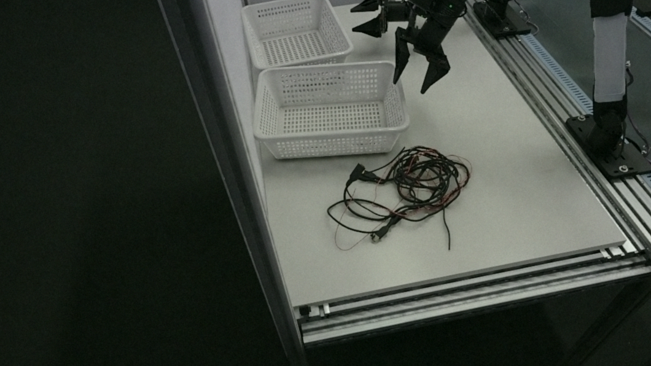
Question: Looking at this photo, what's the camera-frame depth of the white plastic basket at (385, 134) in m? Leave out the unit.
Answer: 1.02

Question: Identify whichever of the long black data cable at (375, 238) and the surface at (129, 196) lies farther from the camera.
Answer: surface at (129, 196)

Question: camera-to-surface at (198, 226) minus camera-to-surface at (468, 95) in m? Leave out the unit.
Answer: 0.73

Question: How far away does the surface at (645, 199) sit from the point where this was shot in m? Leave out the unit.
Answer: 0.95

